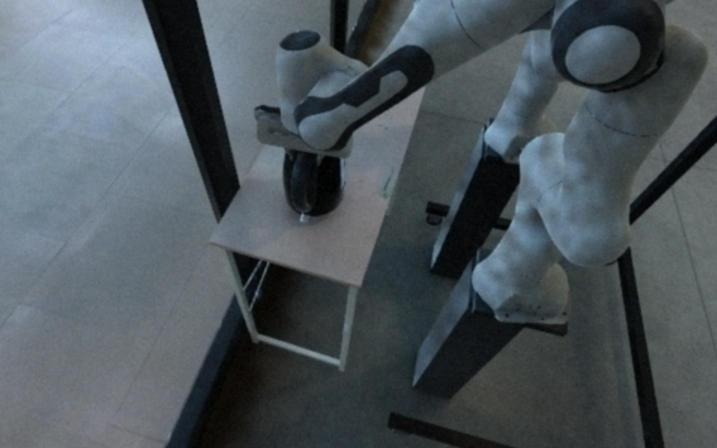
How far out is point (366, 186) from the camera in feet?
3.867

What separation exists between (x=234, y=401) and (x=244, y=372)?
10.4 cm

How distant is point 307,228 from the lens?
108.5 cm

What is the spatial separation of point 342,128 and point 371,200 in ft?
1.679

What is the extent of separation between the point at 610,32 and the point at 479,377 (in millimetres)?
1456

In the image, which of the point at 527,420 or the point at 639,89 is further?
the point at 527,420

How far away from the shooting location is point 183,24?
2.543 ft

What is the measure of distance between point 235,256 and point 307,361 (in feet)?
1.614

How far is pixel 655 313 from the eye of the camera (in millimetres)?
1859

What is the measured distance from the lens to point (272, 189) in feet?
3.770

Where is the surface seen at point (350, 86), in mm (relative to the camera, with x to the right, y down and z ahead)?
(-11, -196, 601)

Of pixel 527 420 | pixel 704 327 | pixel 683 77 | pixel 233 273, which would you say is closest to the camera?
pixel 683 77

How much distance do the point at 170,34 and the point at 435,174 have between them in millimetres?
1621

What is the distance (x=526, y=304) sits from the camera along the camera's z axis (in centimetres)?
94.4

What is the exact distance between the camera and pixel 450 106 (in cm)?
254.5

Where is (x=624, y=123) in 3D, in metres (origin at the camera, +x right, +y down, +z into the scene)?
(0.335, -0.128, 0.549)

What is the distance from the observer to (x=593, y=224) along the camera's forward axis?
651 mm

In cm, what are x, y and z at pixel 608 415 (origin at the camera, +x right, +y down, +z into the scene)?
(91.0, 69.7, 160.3)

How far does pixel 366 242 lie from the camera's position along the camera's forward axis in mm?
1074

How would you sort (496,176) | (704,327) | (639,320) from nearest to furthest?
(496,176), (639,320), (704,327)

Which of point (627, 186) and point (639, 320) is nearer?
point (627, 186)

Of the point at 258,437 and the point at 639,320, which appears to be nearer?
the point at 258,437

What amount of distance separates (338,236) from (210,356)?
2.431 feet
